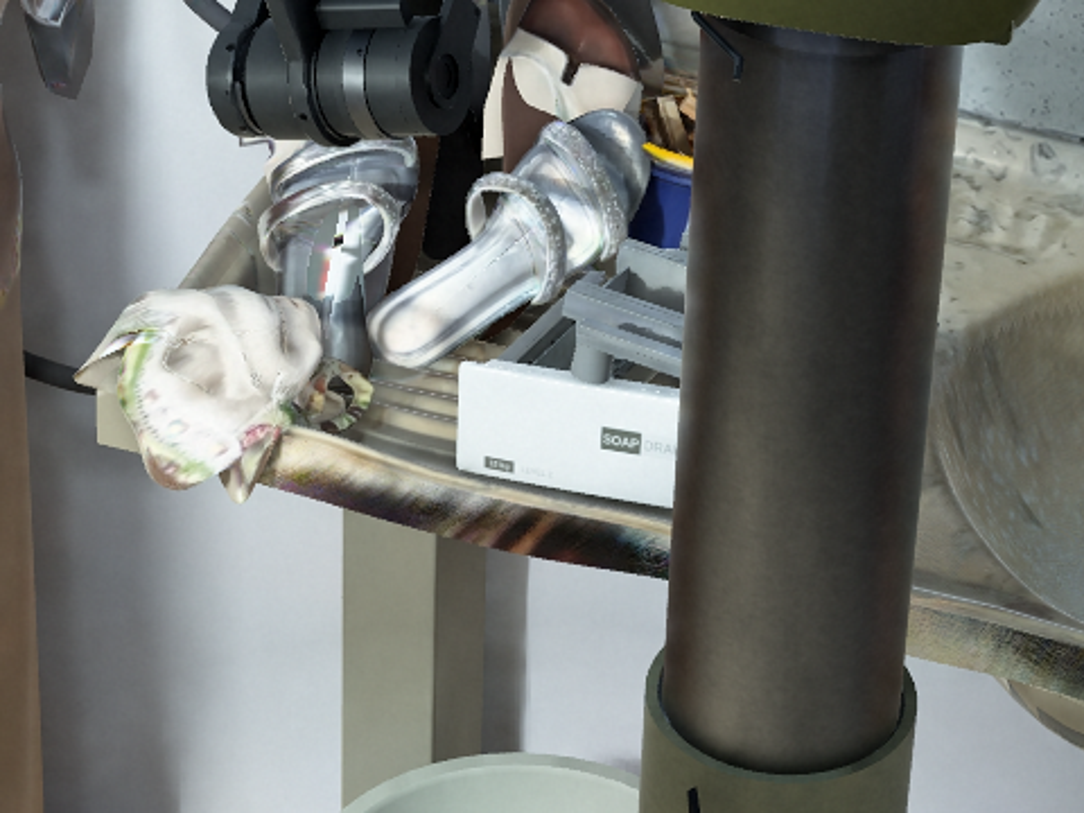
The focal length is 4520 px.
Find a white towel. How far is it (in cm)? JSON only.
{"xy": [181, 346], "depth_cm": 287.5}
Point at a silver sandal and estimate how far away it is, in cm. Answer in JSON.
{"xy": [581, 188], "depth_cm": 306.2}
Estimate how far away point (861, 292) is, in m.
2.354
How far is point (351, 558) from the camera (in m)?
3.445
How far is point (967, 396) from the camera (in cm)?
298.9
